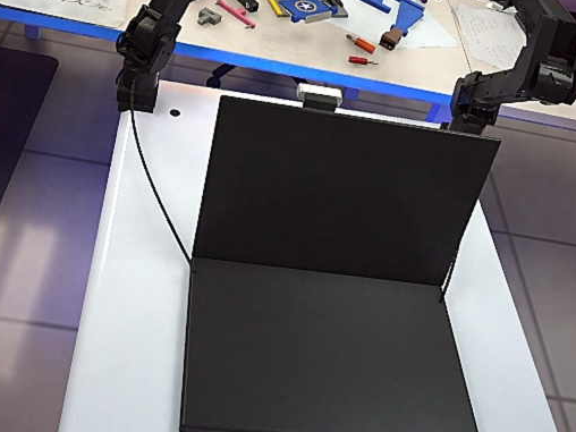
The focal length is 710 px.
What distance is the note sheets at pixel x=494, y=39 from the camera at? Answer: 1.704 m.
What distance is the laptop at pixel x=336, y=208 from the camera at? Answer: 0.980 m.
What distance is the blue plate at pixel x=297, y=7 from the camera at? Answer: 1.434 m.
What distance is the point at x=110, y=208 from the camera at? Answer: 1.059 m.
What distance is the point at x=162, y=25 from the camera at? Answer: 1.139 m.
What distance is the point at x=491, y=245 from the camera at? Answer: 1.202 m.
